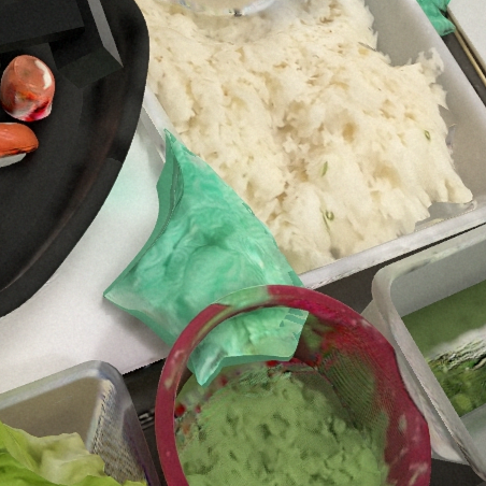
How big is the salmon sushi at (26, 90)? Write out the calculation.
True size ≈ 4.4 cm
Endpoints: (21, 120), (32, 57)
Size in pixels = √((32 - 21)² + (120 - 57)²) = 64 px
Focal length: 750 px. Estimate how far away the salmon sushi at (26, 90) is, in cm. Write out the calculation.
Distance from the camera = focal length · true size / size in pixels = 750 · 4.4 / 64 = 51.6 cm
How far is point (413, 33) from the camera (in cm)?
68.8
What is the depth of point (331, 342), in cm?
50.8
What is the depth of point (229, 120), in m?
0.593
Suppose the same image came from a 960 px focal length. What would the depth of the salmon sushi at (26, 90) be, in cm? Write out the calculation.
Distance from the camera = focal length · true size / size in pixels = 960 · 4.4 / 64 = 66.0 cm
